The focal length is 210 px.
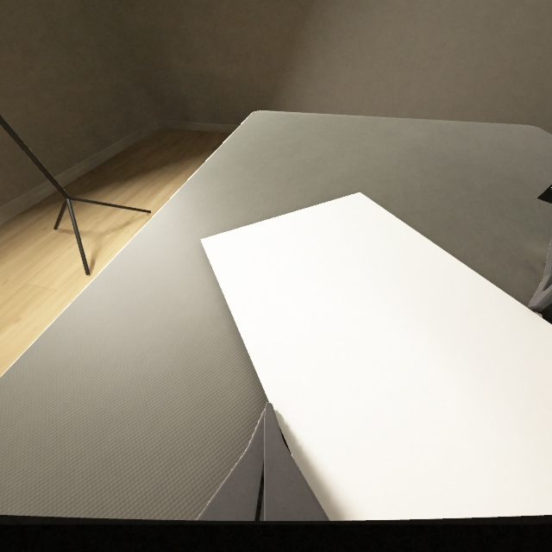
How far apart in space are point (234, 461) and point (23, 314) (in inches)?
55.82

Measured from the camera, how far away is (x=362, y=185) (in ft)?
0.929

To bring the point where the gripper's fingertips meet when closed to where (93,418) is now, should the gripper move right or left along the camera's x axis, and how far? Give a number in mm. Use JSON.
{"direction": "left", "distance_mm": 101}

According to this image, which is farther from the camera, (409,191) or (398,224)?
(409,191)

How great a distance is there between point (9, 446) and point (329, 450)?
17.2 centimetres

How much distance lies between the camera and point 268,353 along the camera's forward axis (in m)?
0.133

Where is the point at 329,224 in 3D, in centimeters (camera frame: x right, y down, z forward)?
(5.6, -5.4, 21.8)

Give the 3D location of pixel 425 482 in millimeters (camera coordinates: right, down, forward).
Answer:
(70, 96, 97)

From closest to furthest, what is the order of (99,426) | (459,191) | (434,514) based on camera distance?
(434,514)
(99,426)
(459,191)

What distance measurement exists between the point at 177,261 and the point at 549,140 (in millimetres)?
665

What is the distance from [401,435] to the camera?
10.8 centimetres

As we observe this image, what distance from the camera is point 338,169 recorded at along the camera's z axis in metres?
0.312

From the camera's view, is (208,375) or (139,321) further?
(139,321)

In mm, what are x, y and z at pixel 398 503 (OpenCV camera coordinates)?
(54, 101, 92)

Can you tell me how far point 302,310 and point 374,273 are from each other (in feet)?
0.243

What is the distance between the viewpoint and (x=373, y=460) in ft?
0.333

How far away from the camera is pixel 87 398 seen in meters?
0.127

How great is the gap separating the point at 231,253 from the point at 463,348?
0.610 ft

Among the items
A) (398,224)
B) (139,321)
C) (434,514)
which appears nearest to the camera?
(434,514)

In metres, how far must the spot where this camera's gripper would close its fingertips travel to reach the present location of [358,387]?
0.054

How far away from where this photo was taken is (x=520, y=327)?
14.7cm

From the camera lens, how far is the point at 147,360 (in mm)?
141

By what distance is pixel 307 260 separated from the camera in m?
0.186

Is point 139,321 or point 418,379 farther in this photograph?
point 139,321

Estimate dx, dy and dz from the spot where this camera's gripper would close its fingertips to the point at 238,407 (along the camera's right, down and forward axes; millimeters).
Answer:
(-18, 1, 7)

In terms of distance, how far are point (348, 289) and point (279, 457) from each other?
0.121 meters

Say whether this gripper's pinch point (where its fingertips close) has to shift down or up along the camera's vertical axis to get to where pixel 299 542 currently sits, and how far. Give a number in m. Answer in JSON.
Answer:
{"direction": "up", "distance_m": 0.059}
